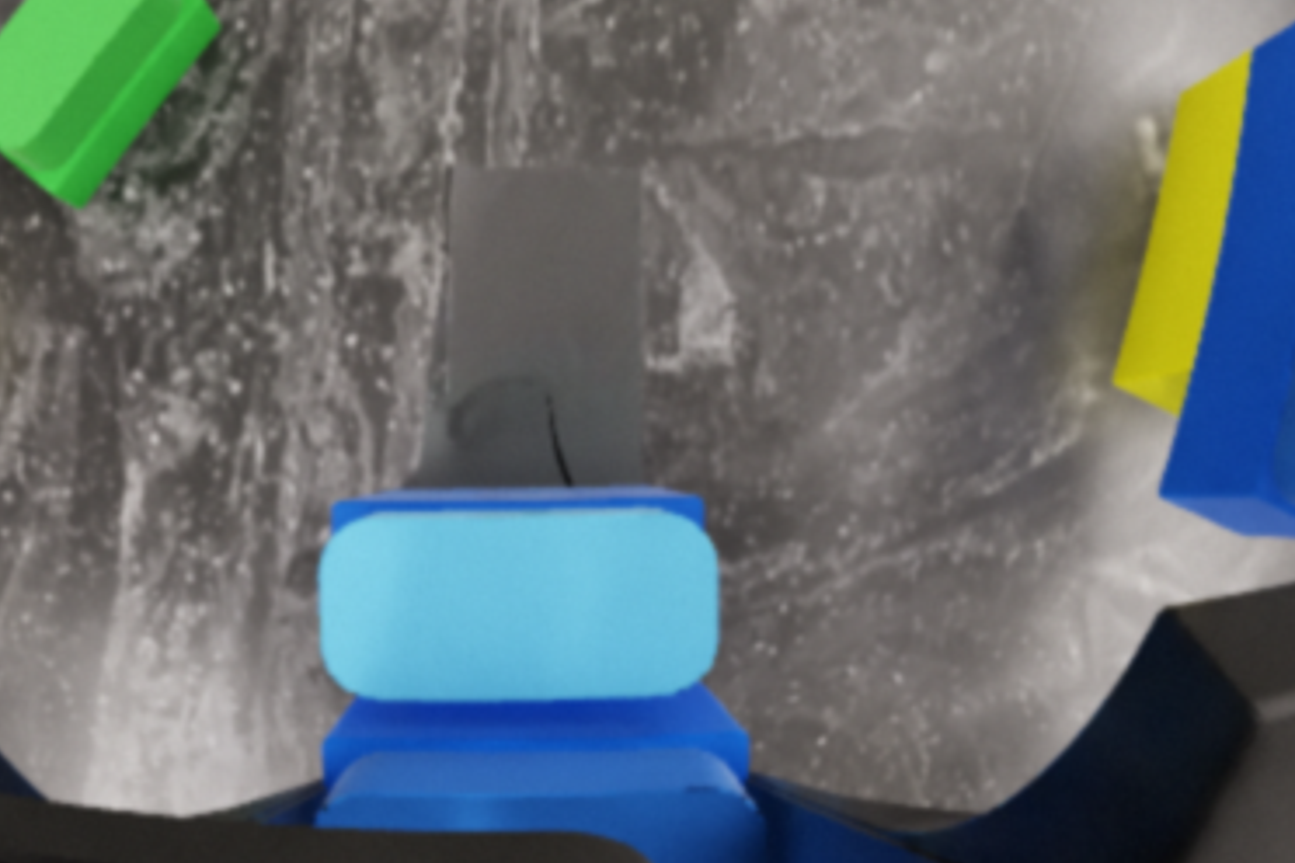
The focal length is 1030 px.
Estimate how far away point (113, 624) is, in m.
0.238
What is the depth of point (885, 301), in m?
0.252
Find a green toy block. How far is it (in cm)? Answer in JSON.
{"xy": [57, 88], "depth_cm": 22.2}
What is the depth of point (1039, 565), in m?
0.240
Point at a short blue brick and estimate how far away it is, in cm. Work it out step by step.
Position in the image: (631, 568)
Edges: (321, 595), (717, 595)
Span in the image = 717 - 321 = 396 px
Physical span ~ 5.9 cm
Distance from the camera = focal length * physical span / span in the image = 1030 * 5.9 / 396 = 15.3 cm
